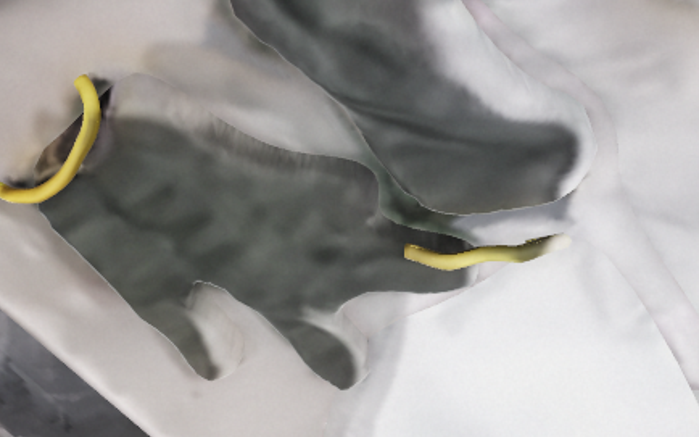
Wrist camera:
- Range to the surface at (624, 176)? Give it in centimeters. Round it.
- 35 centimeters
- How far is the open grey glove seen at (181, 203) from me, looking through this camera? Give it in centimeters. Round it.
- 31 centimeters
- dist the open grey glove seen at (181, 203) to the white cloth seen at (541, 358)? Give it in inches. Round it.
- 8 inches
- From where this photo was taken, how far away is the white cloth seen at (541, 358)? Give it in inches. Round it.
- 16 inches
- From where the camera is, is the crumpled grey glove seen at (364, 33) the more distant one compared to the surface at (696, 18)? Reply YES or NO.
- NO
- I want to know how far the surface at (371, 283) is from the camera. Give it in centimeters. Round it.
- 35 centimeters
